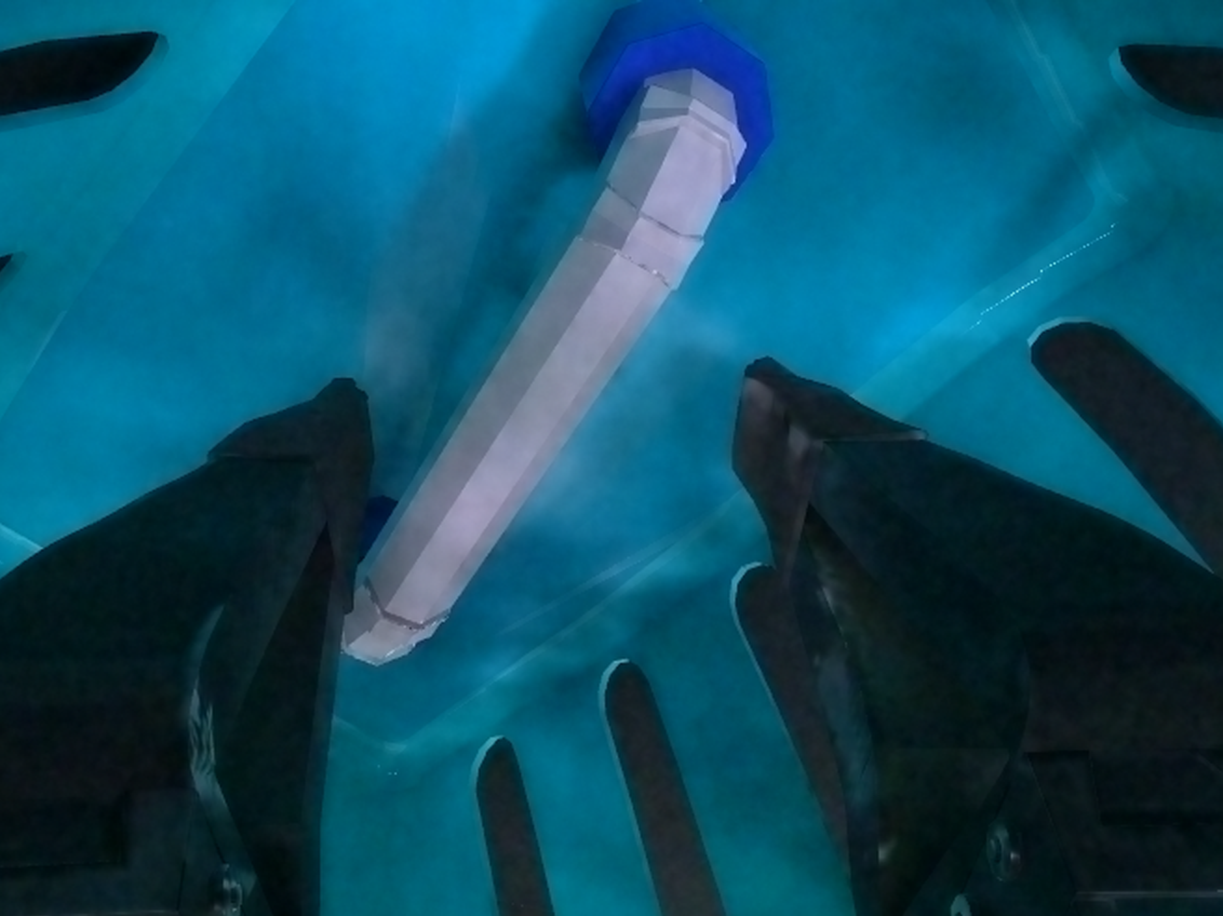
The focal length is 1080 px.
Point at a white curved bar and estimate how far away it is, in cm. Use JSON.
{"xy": [700, 97], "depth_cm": 12.6}
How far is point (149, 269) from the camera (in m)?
0.157
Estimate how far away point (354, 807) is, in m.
0.219
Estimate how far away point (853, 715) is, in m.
0.120
